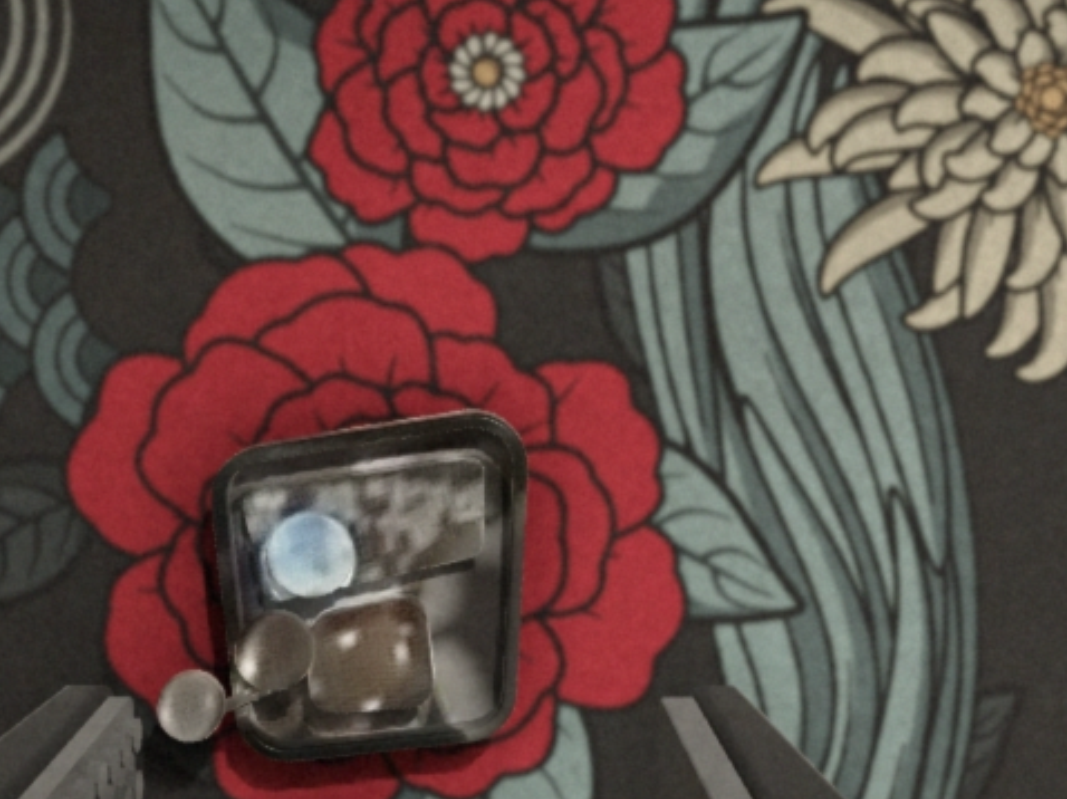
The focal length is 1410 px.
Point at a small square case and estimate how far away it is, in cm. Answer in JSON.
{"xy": [311, 536], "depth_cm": 15.6}
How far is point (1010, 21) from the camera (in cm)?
15.9
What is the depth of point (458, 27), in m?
0.159
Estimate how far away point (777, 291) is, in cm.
16.2
